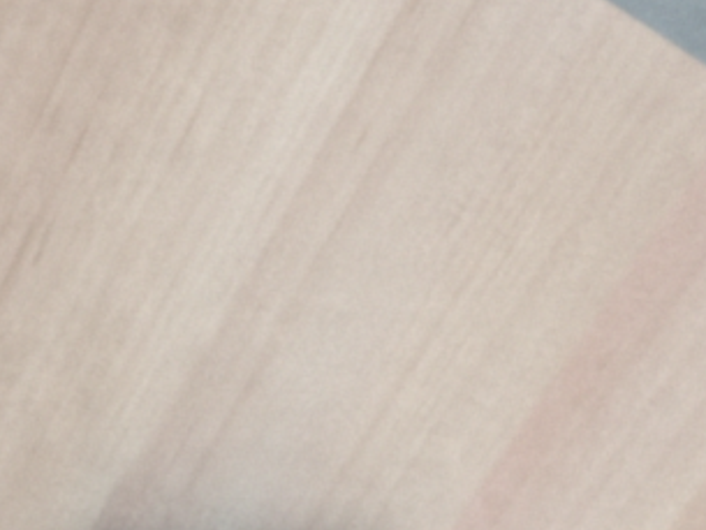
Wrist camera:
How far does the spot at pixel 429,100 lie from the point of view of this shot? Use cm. 14.5
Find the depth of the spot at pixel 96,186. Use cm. 11.7
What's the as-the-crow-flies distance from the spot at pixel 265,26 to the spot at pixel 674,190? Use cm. 10.6
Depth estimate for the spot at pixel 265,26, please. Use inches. 5.2
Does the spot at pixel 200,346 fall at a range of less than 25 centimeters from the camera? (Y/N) Y
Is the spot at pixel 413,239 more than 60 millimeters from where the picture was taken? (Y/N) Y
